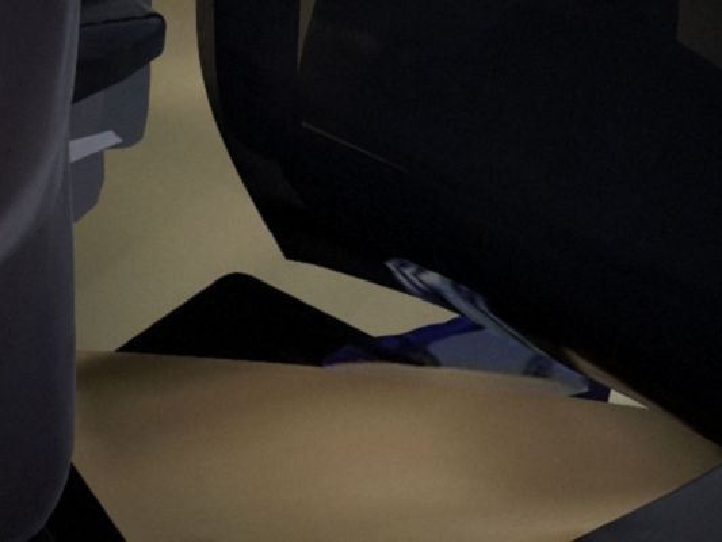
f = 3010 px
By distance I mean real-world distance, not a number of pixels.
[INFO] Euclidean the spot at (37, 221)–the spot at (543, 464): 0.64 meters.
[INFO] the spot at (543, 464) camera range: 1.60 meters.
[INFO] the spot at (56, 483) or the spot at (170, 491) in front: The spot at (56, 483).
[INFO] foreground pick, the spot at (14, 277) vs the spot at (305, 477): The spot at (14, 277).
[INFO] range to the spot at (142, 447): 1.62 meters.
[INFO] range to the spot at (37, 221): 1.01 meters.
